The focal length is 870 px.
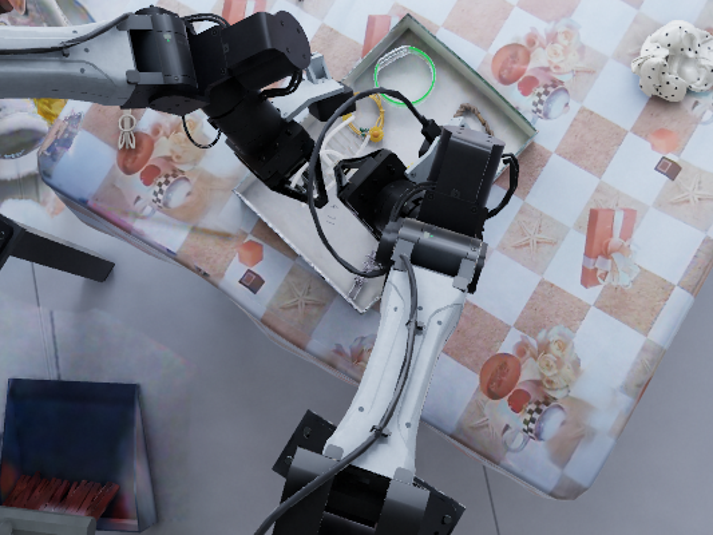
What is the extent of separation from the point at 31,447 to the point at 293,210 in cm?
84.9

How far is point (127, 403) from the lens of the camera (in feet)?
5.200

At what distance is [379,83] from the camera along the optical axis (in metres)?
1.050

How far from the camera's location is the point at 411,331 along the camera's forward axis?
633 millimetres

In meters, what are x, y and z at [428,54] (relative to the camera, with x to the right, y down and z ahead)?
(0.087, -0.257, 1.051)

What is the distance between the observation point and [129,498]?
156.4cm

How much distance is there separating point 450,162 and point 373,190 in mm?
122

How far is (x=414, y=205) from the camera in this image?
797 millimetres

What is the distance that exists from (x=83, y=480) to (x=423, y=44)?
3.294 feet

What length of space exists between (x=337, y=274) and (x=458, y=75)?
27.9cm

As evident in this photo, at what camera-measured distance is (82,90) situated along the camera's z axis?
739 mm

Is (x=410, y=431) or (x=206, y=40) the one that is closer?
(x=410, y=431)

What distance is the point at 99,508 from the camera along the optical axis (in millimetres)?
1490

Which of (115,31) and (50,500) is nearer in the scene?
(115,31)

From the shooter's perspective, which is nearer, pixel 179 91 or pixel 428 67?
pixel 179 91

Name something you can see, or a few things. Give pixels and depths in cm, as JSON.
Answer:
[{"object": "green plastic bangle", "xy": [404, 51], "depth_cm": 103.3}, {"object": "dark blue rectangular panel", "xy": [111, 416], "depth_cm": 158.4}, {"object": "white dotted scrunchie", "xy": [688, 64], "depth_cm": 102.1}]

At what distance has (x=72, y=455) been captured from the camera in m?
1.580

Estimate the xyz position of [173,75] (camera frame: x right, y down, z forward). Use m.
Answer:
(-0.159, -0.167, 0.758)
